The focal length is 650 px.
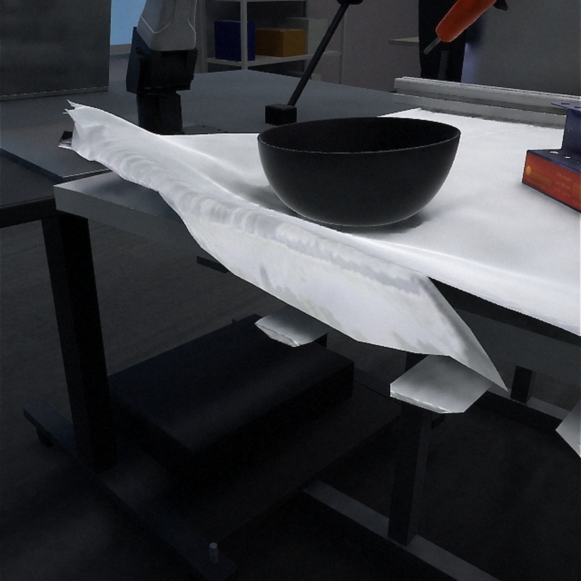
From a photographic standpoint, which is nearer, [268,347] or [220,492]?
[220,492]

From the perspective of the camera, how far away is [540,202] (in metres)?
0.609

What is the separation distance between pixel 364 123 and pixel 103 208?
260 mm

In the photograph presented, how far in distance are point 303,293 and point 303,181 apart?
131mm

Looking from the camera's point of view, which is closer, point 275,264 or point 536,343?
point 536,343

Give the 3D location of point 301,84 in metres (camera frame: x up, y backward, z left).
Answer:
(0.387, -1.223, -0.021)

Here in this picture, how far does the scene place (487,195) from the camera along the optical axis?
2.062 ft

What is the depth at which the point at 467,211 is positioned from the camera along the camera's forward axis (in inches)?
22.62

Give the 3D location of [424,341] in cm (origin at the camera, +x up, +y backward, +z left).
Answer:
(-2.9, -36.1, -7.4)

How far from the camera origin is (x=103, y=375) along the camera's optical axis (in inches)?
52.63

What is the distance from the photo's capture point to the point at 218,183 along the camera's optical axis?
1.803 feet

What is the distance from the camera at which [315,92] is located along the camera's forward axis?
63.14 inches

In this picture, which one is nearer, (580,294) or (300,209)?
(580,294)

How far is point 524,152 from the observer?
0.800 m

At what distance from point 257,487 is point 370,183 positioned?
1034 mm

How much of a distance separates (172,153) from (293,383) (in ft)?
3.421

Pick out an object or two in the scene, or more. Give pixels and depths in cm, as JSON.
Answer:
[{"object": "black bowl", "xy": [313, 161], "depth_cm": 48.5}]

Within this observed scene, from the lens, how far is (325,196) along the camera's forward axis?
0.500 meters
